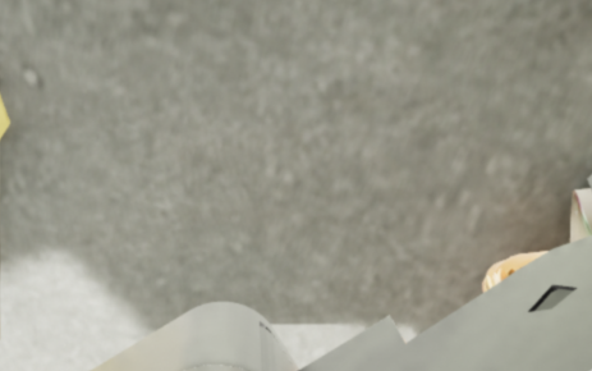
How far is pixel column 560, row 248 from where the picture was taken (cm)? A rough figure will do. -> About 6 cm.
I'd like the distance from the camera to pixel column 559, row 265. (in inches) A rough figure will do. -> It's roughly 2 in from the lens.
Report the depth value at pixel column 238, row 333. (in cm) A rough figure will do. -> 7 cm or so.
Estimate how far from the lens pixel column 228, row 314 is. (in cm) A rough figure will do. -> About 7 cm.
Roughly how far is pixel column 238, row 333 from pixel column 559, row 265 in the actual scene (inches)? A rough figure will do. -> It comes to 1 in.
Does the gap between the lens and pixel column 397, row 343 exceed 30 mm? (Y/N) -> Y.
